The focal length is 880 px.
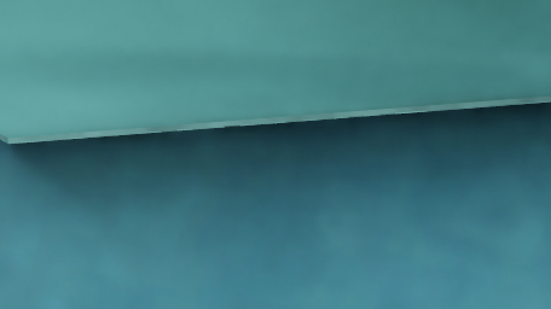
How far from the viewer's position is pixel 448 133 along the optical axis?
0.187m

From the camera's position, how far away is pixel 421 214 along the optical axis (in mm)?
184

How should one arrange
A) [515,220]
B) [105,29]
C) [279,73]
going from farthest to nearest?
[515,220] → [279,73] → [105,29]

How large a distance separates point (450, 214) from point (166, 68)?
0.069m

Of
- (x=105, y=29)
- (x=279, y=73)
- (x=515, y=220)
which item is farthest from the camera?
(x=515, y=220)

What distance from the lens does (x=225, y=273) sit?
7.28 inches

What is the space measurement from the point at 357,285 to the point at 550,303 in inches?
1.58

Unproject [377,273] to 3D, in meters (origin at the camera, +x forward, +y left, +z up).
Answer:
(0.183, -0.021, -0.025)

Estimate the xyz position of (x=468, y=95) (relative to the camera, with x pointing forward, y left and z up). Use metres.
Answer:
(0.181, -0.040, 0.012)

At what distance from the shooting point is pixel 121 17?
0.420 feet

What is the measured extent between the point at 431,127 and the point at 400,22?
5.5 cm

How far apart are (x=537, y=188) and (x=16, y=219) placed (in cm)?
11.0

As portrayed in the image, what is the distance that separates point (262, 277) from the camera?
7.25 inches

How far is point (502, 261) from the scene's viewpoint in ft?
0.594

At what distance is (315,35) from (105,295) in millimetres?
79

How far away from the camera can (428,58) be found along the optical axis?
0.508ft

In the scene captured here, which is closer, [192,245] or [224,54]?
[224,54]

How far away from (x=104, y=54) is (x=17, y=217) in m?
0.062

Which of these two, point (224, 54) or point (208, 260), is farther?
point (208, 260)

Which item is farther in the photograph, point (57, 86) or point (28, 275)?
point (28, 275)

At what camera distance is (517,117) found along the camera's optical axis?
18.6cm

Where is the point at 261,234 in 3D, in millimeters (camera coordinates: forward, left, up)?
(186, 3, -17)

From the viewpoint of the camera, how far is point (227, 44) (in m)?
0.142
